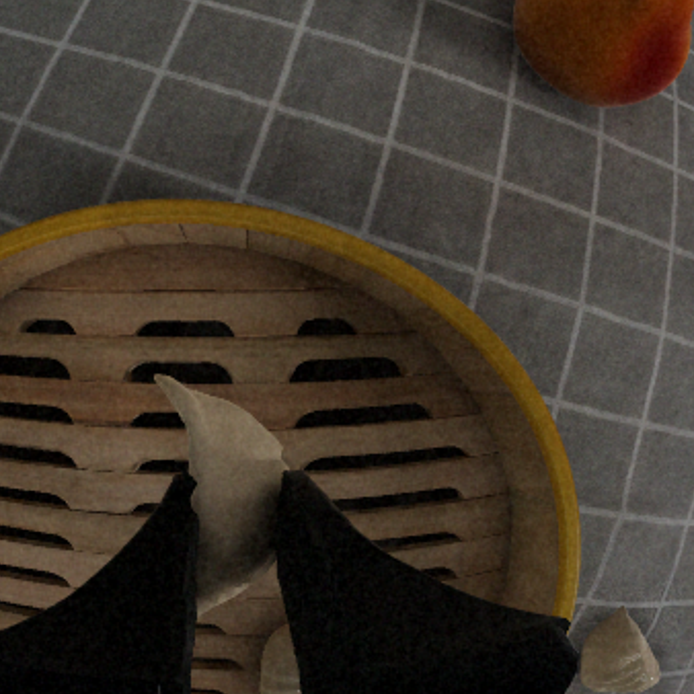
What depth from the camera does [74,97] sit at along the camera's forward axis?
18.1 cm

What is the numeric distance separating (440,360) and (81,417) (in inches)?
4.39

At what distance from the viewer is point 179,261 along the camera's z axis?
160mm

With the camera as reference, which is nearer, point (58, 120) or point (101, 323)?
point (101, 323)

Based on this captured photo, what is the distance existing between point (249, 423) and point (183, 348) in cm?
5.6

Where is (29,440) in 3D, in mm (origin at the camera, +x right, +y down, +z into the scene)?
(-94, 34, 152)

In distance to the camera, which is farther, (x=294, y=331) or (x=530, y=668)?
(x=294, y=331)

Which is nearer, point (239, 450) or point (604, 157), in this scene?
point (239, 450)

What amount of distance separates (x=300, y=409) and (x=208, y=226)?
0.062m

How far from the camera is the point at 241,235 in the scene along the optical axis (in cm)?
14.7

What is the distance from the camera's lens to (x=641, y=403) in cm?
22.2

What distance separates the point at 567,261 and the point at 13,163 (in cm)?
22.6

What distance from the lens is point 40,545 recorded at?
153 mm

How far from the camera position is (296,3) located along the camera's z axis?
0.199 meters

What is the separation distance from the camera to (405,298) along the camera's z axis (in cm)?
15.3

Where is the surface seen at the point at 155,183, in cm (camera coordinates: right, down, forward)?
(-7.0, -5.9, 18.7)

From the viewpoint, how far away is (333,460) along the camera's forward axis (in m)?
0.194
